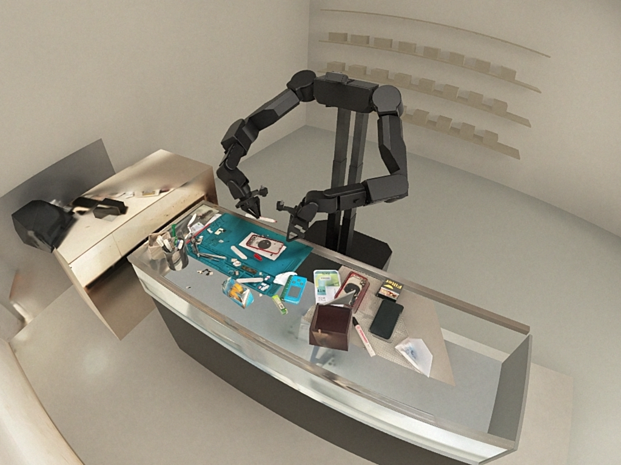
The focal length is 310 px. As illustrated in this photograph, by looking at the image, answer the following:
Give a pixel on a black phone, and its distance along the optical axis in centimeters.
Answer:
[385,310], 102.4 centimeters

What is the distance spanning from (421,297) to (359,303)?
238 millimetres

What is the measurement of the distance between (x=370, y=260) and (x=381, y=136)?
1018 mm

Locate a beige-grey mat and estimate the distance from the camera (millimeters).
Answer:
[422, 322], 997 millimeters

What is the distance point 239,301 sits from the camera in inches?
39.67

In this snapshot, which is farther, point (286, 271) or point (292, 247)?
point (292, 247)

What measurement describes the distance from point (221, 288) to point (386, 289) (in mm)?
580

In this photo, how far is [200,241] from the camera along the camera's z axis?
1.266 metres

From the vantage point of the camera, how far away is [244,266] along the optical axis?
116.8 centimetres

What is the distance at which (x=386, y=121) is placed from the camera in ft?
3.755

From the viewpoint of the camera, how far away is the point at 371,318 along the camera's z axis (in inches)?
39.84

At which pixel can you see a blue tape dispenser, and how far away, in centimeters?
(233, 289), 102.7 centimeters

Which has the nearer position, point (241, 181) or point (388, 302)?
point (388, 302)

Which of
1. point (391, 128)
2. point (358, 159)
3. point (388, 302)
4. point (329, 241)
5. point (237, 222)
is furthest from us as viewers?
point (329, 241)

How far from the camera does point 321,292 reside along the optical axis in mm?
1080

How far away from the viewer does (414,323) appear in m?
0.996

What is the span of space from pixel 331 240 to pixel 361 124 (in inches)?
30.20

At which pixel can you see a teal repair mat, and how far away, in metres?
[282, 265], 1.185 metres

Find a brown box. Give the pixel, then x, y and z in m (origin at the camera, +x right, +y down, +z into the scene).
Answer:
(336, 321), at (0.084, 0.288, 0.990)

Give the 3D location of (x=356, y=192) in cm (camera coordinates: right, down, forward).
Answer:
(16.1, -14.1, 108.9)

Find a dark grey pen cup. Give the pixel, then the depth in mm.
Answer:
(181, 261), 1122 mm

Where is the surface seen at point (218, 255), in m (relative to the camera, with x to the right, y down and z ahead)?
(-0.368, 0.090, 1.212)

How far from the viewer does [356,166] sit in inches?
60.77
